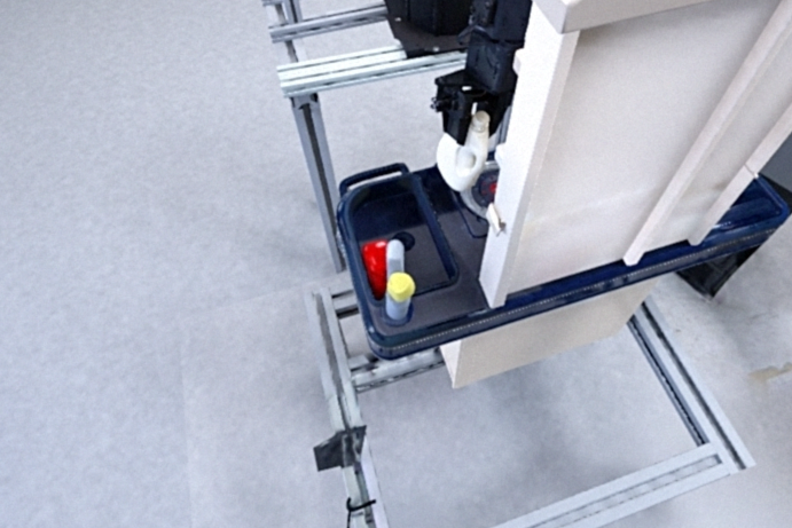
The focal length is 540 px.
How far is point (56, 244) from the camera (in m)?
1.168
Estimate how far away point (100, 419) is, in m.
0.957
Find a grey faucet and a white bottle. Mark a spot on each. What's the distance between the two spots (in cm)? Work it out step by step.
Grey faucet: pixel (404, 284), depth ≈ 45.9 cm
White bottle: pixel (449, 158), depth ≈ 52.9 cm
Offset in the image plane ≈ 11.9 cm
Depth offset = 52.9 − 45.9 = 7.0 cm
Distance = √(offset in the image plane² + depth offset²) = √(11.9² + 7.0²) = 13.8 cm
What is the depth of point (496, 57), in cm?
43.3
